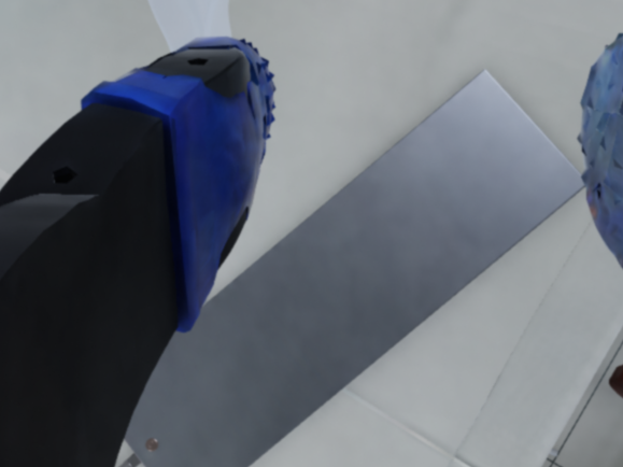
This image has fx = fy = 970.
> Tell me which of the spot at pixel <257, 78> and the spot at pixel <365, 250> is more distant from the lens.
The spot at pixel <365, 250>.
> Quick one: depth of the metal plate at <348, 269>?
About 11.0 in.
> How far back from the lens is the spot at pixel <357, 298>?
About 10.9 in.
> I need the actual distance from the metal plate at <348, 269> to the spot at pixel <339, 383>, not the on-screen one.
About 1.3 in.
> How far is the spot at pixel <432, 263> from where the picture was taken?
About 10.9 in.
> Please tell me whether the spot at pixel <135, 211> or the spot at pixel <268, 444> is farther from the camera.
The spot at pixel <268, 444>.
> How long would a straight line from the spot at pixel <365, 250> to the spot at pixel <257, 78> be?
About 6.8 in.
